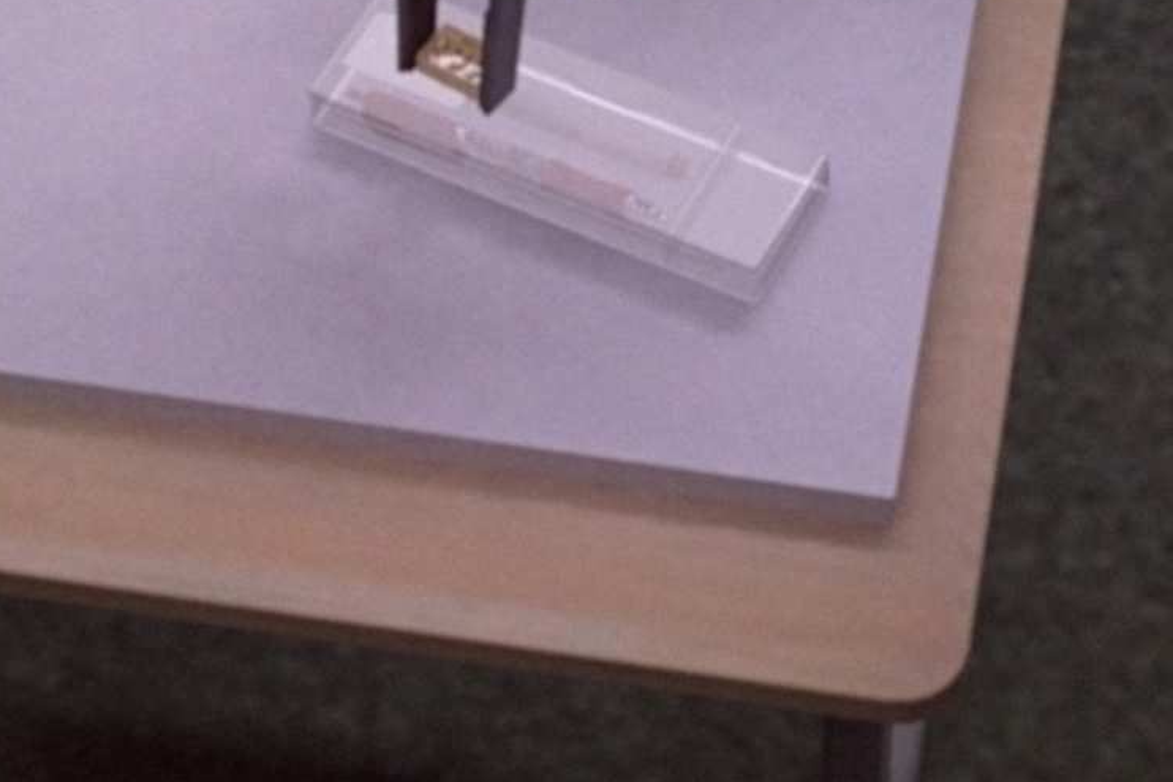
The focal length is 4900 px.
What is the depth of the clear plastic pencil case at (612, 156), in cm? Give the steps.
Physical size ≈ 21.2 cm
Edges: (336, 46), (802, 232)
Size in the image = √((802 - 336)² + (232 - 46)²) = 502 px
Depth = focal length · physical size / size in the image = 4900 · 21.2 / 502 = 206.9 cm
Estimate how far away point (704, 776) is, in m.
2.610
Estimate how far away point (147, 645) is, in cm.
268.1
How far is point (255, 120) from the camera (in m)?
2.056
